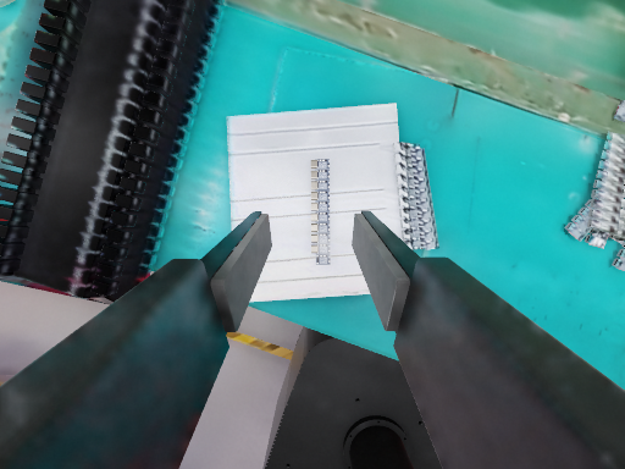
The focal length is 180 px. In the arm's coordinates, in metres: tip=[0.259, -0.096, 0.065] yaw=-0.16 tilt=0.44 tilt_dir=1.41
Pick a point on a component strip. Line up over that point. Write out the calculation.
Component strip: at (599, 241)
Where the gripper would land: (312, 232)
Gap right in the picture ≈ 0.307 m
Gap up in the picture ≈ -0.012 m
Picture right, in the arm's axes = (cos(yaw), sin(yaw)) = (cos(-0.16), sin(-0.16)) = (0.987, -0.159)
Picture up, in the arm's axes = (-sin(yaw), cos(yaw)) = (0.159, 0.987)
Move = gap right × picture right + gap up × picture up = 0.307 × (0.987, -0.159) + (-0.012) × (0.159, 0.987) = (0.301, -0.061) m
New position = tip + move = (0.259, -0.096) + (0.301, -0.061) = (0.560, -0.157) m
Distance to move = √(0.301² + (-0.061)²) = 0.307 m
Lined up to begin with (within 0.02 m)? 0.307 ≥ 0.02, so no
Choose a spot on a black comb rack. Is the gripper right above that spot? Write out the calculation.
Black comb rack: at (53, 236)
Where the gripper would land: (312, 232)
Gap right in the picture ≈ -0.231 m
Gap up in the picture ≈ -0.002 m
Picture right, in the arm's axes = (cos(yaw), sin(yaw)) = (cos(-0.16), sin(-0.16)) = (0.987, -0.159)
Picture up, in the arm's axes = (-sin(yaw), cos(yaw)) = (0.159, 0.987)
Move = gap right × picture right + gap up × picture up = -0.231 × (0.987, -0.159) + (-0.002) × (0.159, 0.987) = (-0.228, 0.035) m
New position = tip + move = (0.259, -0.096) + (-0.228, 0.035) = (0.031, -0.061) m
Distance to move = √((-0.228)² + 0.035²) = 0.231 m
Lined up (within 0.02 m)? 0.231 ≥ 0.02, so no
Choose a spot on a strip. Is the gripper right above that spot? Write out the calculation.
Strip: at (424, 237)
Where the gripper would land: (312, 232)
Gap right in the picture ≈ 0.118 m
Gap up in the picture ≈ -0.006 m
Picture right, in the arm's axes = (cos(yaw), sin(yaw)) = (cos(-0.16), sin(-0.16)) = (0.987, -0.159)
Picture up, in the arm's axes = (-sin(yaw), cos(yaw)) = (0.159, 0.987)
Move = gap right × picture right + gap up × picture up = 0.118 × (0.987, -0.159) + (-0.006) × (0.159, 0.987) = (0.116, -0.025) m
New position = tip + move = (0.259, -0.096) + (0.116, -0.025) = (0.375, -0.121) m
Distance to move = √(0.116² + (-0.025)²) = 0.119 m
Lined up (within 0.02 m)? 0.119 ≥ 0.02, so no
